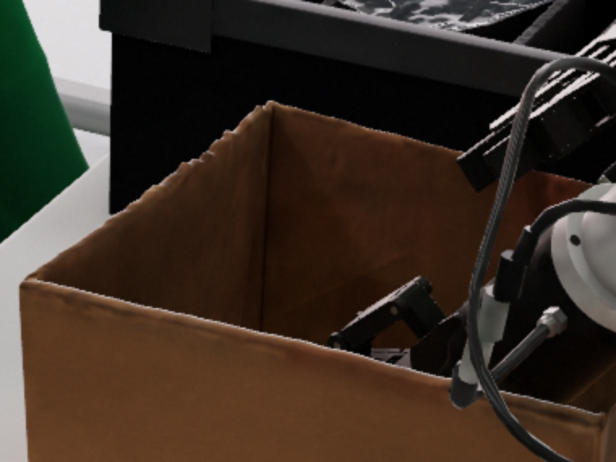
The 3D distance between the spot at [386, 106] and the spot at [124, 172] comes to 0.6 ft.
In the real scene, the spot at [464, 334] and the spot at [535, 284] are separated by 0.2 ft, point to point.
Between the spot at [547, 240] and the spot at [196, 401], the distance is 0.7 ft.
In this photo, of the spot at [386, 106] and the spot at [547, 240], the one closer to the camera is the spot at [547, 240].
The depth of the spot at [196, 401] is 9.3 ft.
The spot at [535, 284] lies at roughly 9.0 ft from the camera.
